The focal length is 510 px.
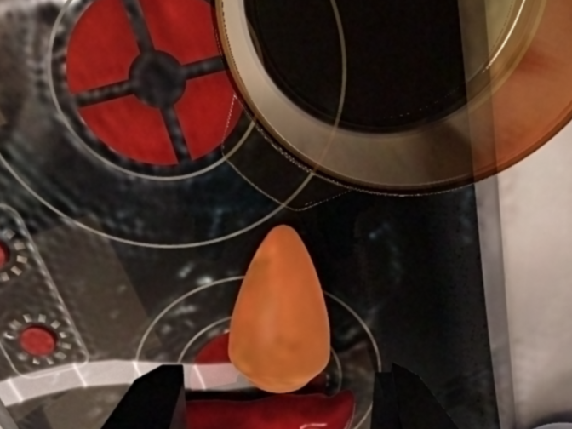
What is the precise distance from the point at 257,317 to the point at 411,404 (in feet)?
0.165

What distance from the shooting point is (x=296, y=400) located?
18.2 centimetres

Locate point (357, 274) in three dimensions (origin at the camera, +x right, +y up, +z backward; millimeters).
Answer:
(24, -20, -173)

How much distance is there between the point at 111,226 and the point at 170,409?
0.230 feet

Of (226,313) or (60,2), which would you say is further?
(226,313)

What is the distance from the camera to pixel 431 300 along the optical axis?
179 mm

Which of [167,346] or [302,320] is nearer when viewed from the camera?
[302,320]

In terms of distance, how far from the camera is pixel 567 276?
18.1cm

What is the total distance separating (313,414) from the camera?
6.91 inches

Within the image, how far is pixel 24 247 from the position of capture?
0.165m

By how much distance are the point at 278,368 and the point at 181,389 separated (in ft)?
0.115

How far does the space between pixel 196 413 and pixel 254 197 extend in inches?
3.17

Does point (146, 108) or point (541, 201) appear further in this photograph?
point (541, 201)

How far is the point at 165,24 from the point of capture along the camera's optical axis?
0.138 m

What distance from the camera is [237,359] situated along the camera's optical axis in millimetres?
153

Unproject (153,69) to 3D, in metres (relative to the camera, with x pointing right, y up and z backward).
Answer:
(-0.037, 0.041, -0.143)

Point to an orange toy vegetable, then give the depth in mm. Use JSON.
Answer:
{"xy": [294, 328], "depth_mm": 147}

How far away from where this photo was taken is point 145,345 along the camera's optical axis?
0.601 feet
